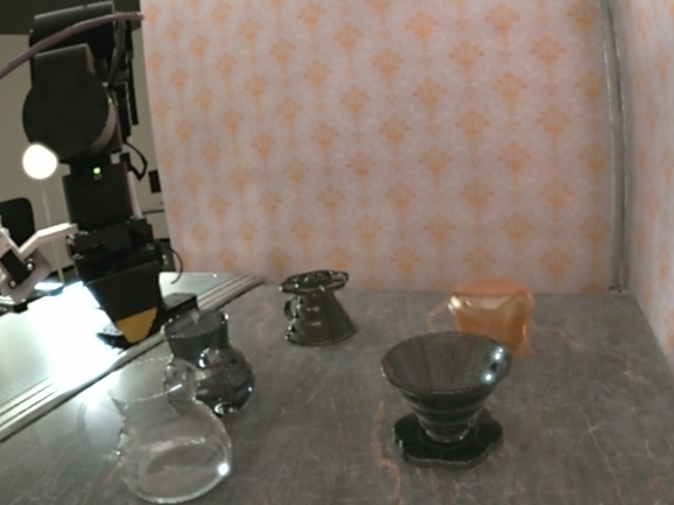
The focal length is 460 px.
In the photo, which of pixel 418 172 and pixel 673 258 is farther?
pixel 418 172

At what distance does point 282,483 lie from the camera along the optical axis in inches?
13.38

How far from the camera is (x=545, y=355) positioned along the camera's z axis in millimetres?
490

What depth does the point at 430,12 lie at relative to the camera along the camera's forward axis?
724 millimetres

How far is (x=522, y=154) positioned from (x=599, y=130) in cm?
14.4

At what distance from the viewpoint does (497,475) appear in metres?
0.31

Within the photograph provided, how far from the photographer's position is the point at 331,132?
863mm

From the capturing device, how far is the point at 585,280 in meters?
0.73

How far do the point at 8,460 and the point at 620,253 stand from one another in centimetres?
92.6

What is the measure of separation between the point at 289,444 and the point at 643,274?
55.3 centimetres

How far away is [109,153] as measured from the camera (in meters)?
0.33

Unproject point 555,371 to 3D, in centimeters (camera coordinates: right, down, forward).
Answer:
(24.1, 12.9, 45.0)

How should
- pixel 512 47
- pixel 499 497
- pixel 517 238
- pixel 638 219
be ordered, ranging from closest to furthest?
pixel 499 497 < pixel 638 219 < pixel 512 47 < pixel 517 238

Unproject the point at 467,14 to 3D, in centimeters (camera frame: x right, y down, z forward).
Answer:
(22.0, -41.8, 70.0)

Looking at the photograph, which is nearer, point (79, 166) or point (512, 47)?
point (79, 166)

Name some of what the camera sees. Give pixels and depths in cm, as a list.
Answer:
- dark green dripper (315, 288): 60.9 cm
- grey dripper (463, 376): 38.0 cm
- orange pitcher (476, 310): 46.5 cm
- clear glass pitcher (161, 423): 31.9 cm

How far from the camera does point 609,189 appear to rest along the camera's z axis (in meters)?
0.68

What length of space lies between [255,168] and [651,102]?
2.467ft
